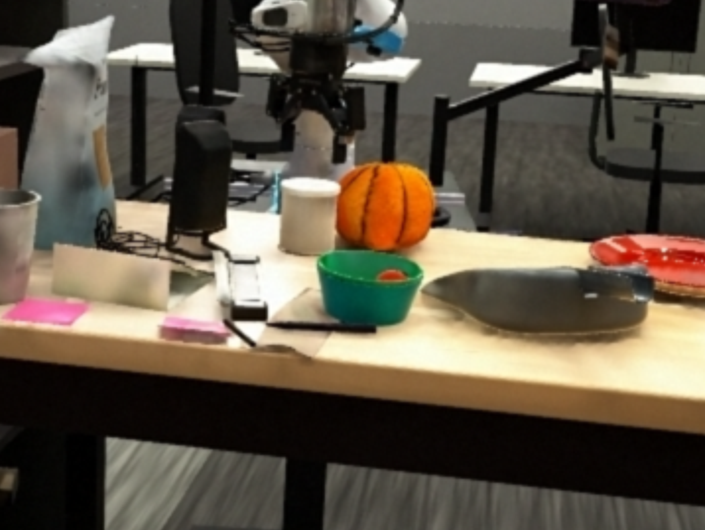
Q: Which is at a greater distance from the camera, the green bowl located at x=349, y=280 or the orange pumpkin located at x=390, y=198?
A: the orange pumpkin
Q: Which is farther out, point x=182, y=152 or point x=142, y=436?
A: point x=182, y=152
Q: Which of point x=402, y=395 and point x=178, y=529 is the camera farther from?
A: point x=178, y=529
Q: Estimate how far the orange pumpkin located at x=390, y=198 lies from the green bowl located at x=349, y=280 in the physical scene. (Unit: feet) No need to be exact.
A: 1 ft
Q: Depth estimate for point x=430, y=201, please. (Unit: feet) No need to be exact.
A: 6 ft
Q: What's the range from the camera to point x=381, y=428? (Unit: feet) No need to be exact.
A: 4 ft
